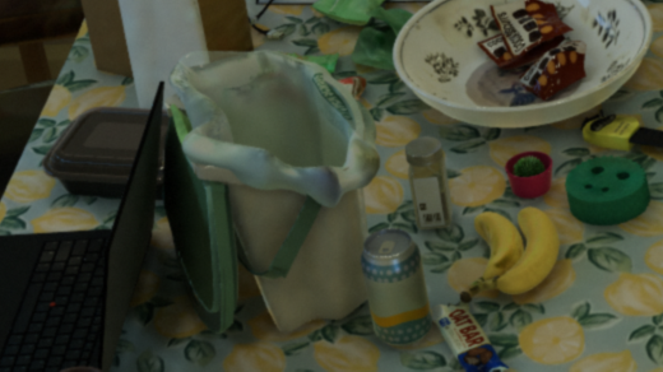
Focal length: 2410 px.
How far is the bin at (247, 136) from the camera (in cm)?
285.2
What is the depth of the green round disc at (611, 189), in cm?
279.7
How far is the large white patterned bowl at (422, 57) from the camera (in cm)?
311.2
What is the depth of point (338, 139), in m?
2.756
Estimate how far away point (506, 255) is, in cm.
271.4
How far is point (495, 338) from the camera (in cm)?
264.2
